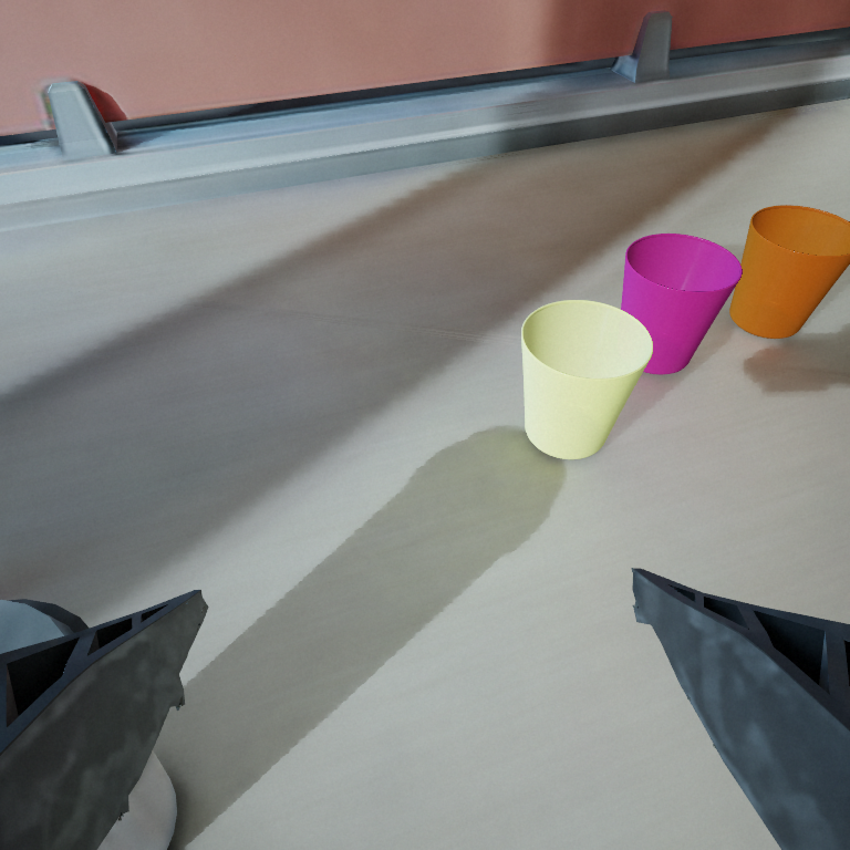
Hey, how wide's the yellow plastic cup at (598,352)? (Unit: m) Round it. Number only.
0.07
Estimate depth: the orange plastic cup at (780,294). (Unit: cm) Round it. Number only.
45
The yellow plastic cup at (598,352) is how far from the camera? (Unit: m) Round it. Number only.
0.40
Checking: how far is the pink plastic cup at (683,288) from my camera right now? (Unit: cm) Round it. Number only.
46
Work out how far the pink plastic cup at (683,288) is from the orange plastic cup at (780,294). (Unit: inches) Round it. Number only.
3
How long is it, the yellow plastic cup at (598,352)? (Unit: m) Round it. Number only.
0.10
